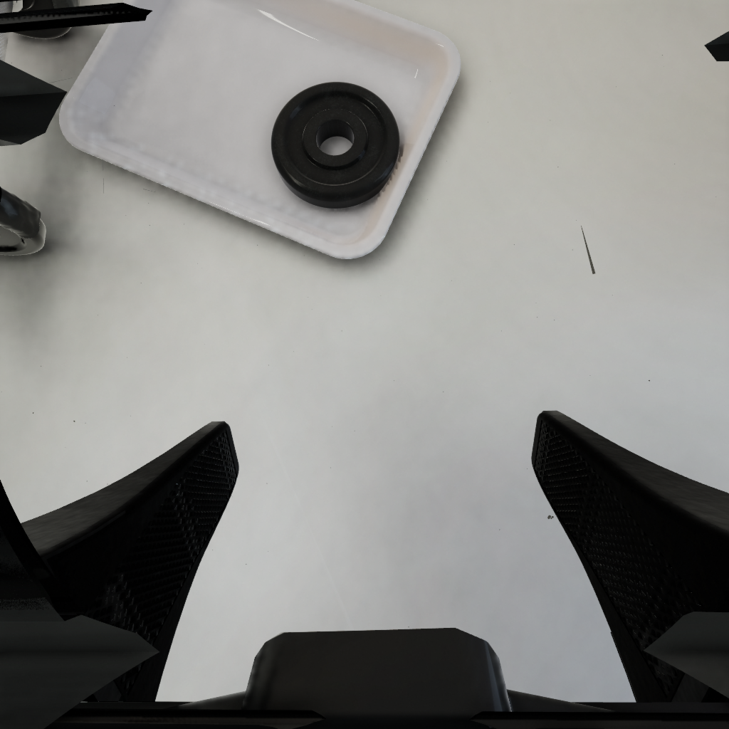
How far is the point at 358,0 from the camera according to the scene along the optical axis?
315mm

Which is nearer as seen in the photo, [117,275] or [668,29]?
[117,275]

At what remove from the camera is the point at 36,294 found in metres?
0.286

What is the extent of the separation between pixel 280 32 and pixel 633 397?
1.288 ft

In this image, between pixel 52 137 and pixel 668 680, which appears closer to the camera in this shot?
pixel 668 680

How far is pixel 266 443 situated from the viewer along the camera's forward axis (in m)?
0.269

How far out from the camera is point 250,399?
0.273 meters

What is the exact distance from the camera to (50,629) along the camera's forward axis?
13mm

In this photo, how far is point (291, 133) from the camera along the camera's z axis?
0.918 feet

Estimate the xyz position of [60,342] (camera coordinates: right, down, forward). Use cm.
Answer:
(-22.5, -1.7, 28.1)

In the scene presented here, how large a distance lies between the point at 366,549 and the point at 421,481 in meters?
0.059

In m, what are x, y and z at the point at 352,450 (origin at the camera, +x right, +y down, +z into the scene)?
(-0.009, 0.061, 0.268)

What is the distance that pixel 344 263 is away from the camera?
0.937 ft

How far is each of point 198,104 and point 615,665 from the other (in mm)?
501

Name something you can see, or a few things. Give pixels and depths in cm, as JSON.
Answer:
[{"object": "black plate", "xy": [339, 119], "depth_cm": 27.8}]

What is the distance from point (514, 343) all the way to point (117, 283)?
298 mm

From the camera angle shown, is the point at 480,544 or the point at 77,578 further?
the point at 480,544

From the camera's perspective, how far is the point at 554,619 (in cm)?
25.2
